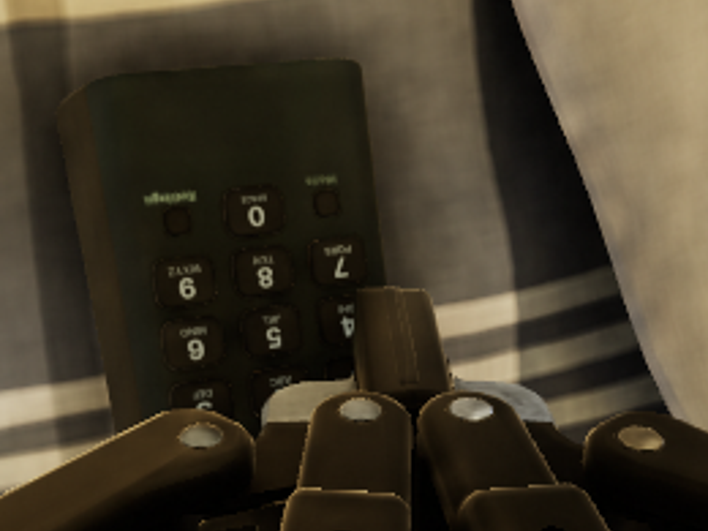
**Question:** sideways + vertical offset from gripper axis to pixel column 330, row 270
Report lengths in cm.
**Answer:** 0.9 cm to the left / 0.9 cm up.

**Question:** What's the distance between the gripper's fingertips and pixel column 347, row 137, in cm?
**Answer:** 3.4 cm.

**Question:** Tell me the along-axis distance from the gripper's tips to pixel column 330, row 270. Report lengths in cm.
**Answer:** 0.7 cm.

